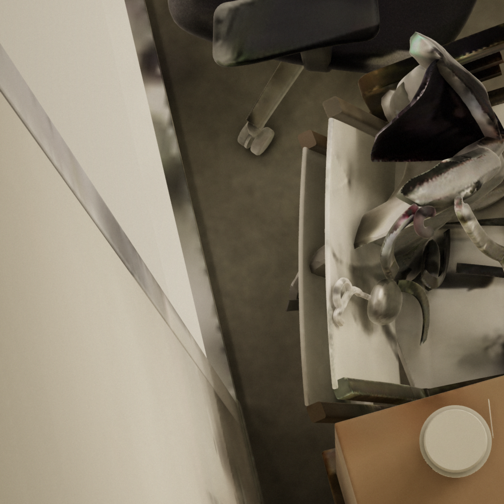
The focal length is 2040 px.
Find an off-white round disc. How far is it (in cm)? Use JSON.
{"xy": [466, 434], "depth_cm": 230.8}
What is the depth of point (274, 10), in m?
3.200
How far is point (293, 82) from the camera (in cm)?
377.8
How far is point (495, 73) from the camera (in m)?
3.206
